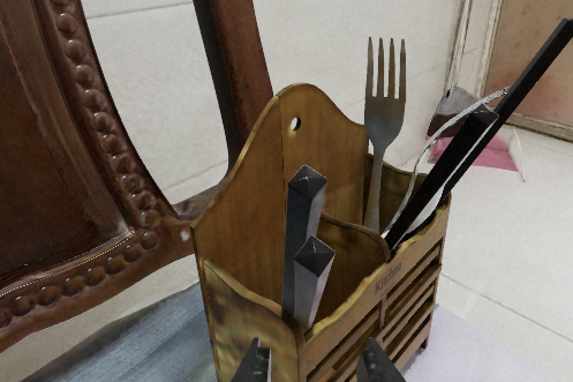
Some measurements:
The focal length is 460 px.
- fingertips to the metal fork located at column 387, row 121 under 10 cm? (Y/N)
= N
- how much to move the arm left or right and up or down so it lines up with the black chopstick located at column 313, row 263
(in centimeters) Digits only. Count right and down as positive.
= +0.0, -1.7
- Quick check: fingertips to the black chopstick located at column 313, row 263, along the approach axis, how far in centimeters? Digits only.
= 0.5
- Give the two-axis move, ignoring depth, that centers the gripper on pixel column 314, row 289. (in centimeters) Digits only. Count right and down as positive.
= +0.1, -0.3
